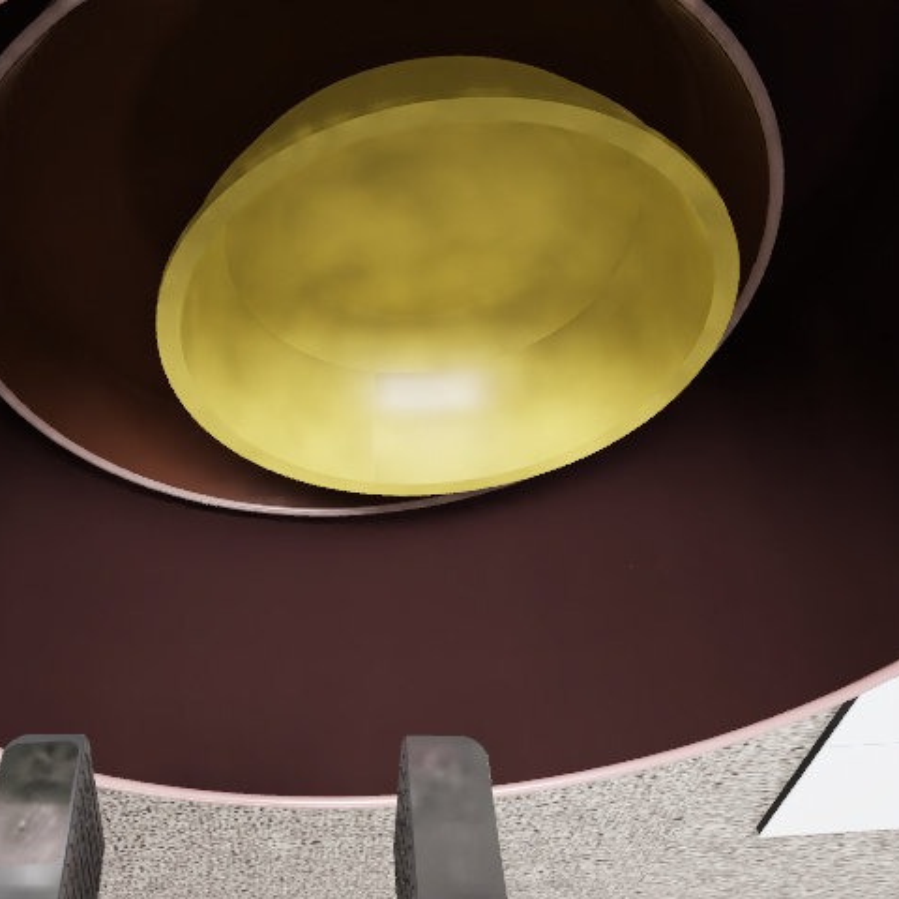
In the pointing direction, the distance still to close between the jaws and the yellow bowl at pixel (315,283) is 0.153m.
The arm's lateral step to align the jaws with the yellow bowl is 0.009m right.
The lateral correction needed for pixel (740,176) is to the right.
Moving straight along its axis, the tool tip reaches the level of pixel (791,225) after 0.162m.
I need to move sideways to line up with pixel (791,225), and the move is 0.108m right.
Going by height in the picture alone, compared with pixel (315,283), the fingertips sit lower.
